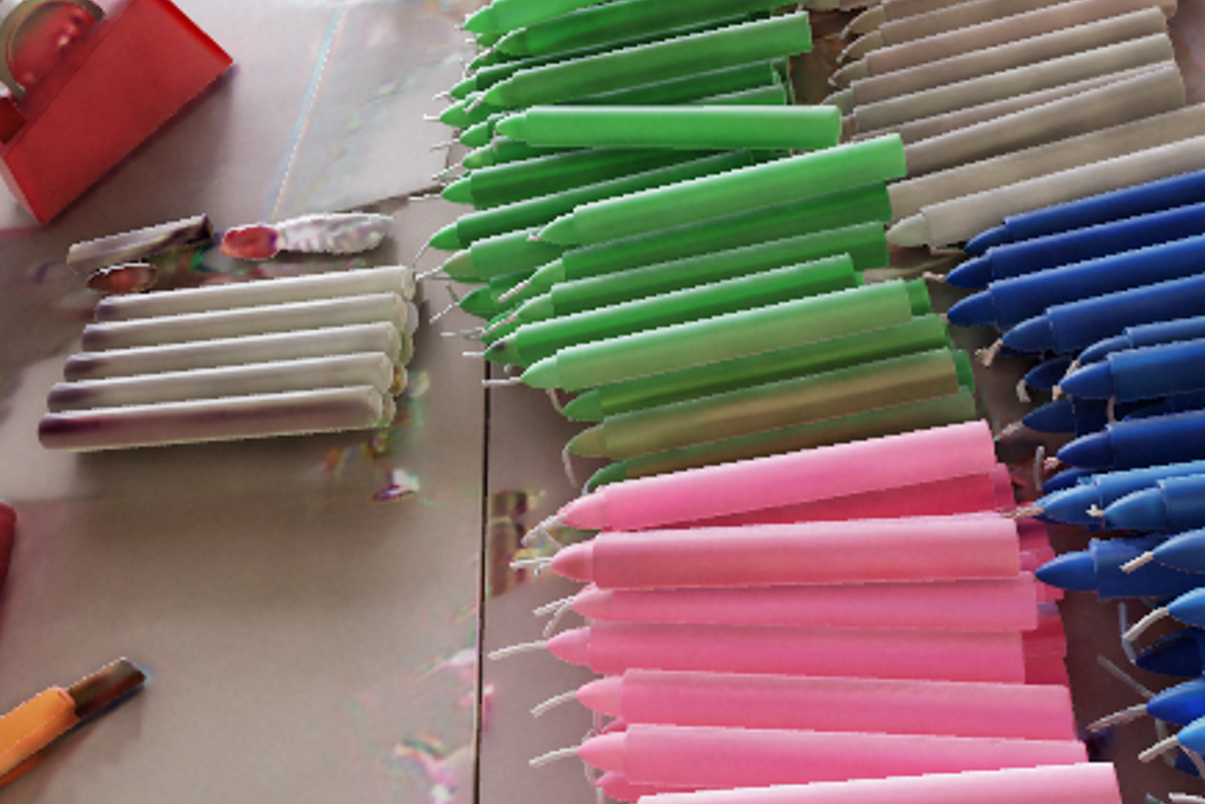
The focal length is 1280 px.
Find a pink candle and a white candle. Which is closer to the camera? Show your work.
Pink candle: at (984, 719), depth ≈ 50.1 cm
White candle: at (932, 220), depth ≈ 70.4 cm
Comparison: 50.1 < 70.4
Closer to the camera: pink candle
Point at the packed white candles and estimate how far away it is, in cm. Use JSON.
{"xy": [159, 339], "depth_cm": 81.9}
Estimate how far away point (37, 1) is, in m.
0.958
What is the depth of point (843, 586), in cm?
54.9
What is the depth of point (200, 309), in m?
0.824
